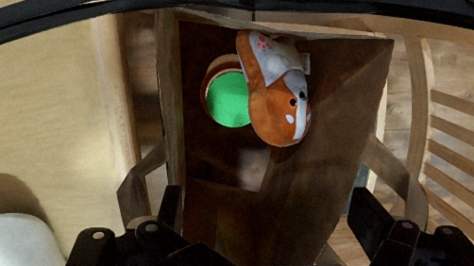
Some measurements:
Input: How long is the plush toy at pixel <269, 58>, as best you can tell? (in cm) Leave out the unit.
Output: 12.0
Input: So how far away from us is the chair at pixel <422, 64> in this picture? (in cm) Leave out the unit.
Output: 45.9
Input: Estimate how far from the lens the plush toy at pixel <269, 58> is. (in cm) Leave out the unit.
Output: 33.6
